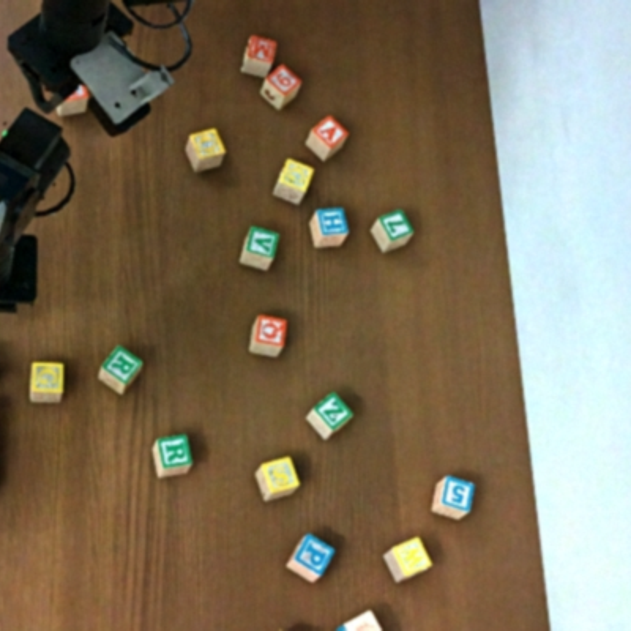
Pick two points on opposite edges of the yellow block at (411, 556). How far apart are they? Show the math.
True size ≈ 4.0 cm
Edge pixels: (389, 568), (425, 550)
Size in pixels = √((425 − 389)² + (568 − 550)²) = 40 px
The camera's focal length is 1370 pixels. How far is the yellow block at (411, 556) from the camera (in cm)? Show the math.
Depth = focal length × true size ÷ size in pixels = 1370 × 4.0 ÷ 40 = 137.0 cm
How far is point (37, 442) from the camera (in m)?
1.31
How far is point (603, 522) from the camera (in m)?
1.23
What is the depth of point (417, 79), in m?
1.55
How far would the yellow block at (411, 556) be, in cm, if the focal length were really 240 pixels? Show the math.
Depth = focal length × true size ÷ size in pixels = 240 × 4.0 ÷ 40 = 24.0 cm
